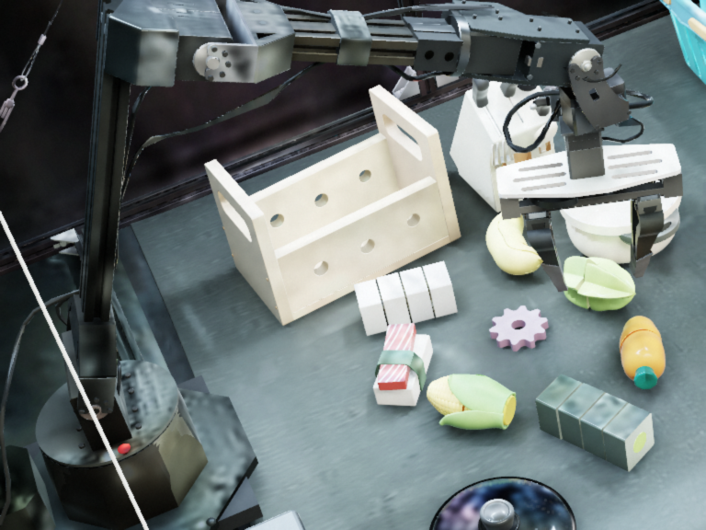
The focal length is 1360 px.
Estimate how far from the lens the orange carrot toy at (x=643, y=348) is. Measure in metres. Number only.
1.2
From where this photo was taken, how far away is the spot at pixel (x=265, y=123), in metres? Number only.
1.6
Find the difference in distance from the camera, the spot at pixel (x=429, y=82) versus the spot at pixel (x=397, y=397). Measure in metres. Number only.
0.4
